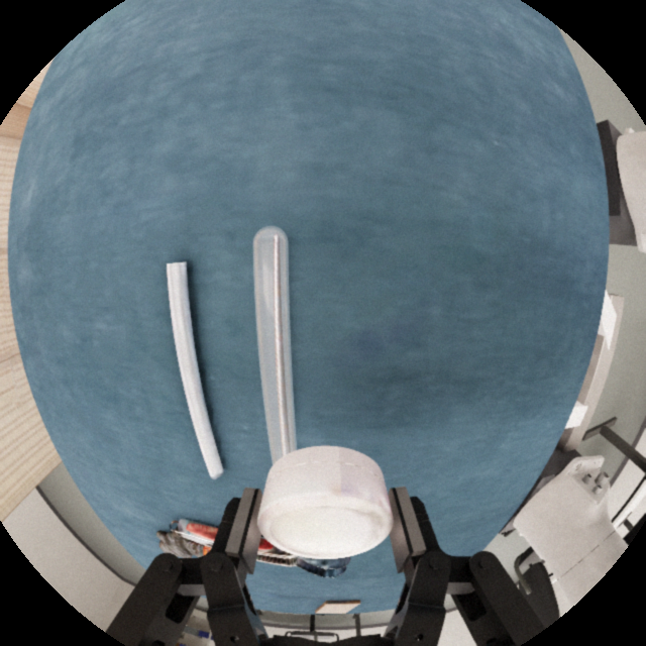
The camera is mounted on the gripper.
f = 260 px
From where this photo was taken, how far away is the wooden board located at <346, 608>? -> Its depth is about 31.9 cm.
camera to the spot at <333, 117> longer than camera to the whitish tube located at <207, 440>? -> No
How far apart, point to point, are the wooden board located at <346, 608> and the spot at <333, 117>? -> Approximately 78.1 cm.
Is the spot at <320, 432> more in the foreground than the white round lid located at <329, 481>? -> No
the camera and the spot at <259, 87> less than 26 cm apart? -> Yes
